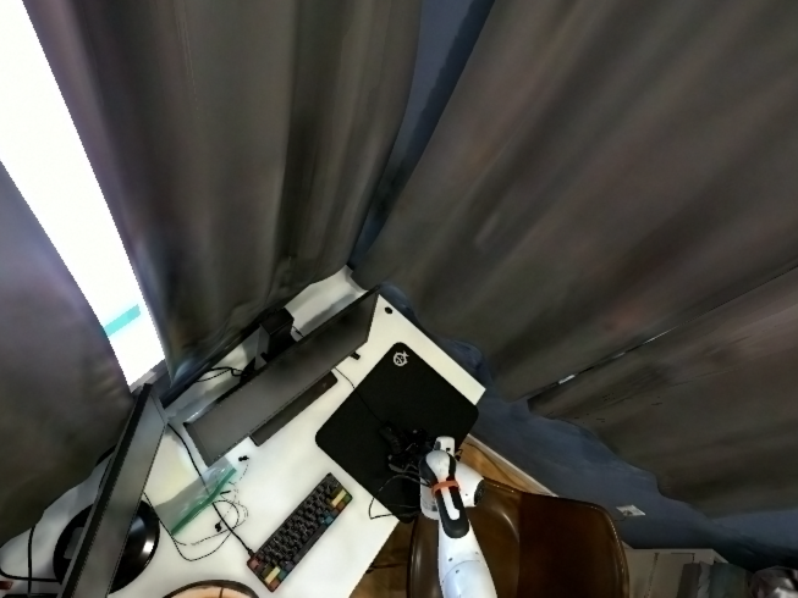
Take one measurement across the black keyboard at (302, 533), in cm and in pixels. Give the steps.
True span: about 10.4 cm
Endpoints: (286, 518), (313, 544)
Span in pixels = sqrt((313 - 286)^2 + (544 - 518)^2) = 37 px
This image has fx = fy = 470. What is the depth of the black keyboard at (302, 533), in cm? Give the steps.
Distance from the camera = focal length * true span / span in pixels = 470 * 10.4 / 37 = 132.1 cm
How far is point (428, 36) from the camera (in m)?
1.034
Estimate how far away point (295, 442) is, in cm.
145.2
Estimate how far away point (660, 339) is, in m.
1.172
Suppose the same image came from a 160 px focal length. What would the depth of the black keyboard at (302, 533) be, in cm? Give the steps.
Distance from the camera = focal length * true span / span in pixels = 160 * 10.4 / 37 = 45.0 cm
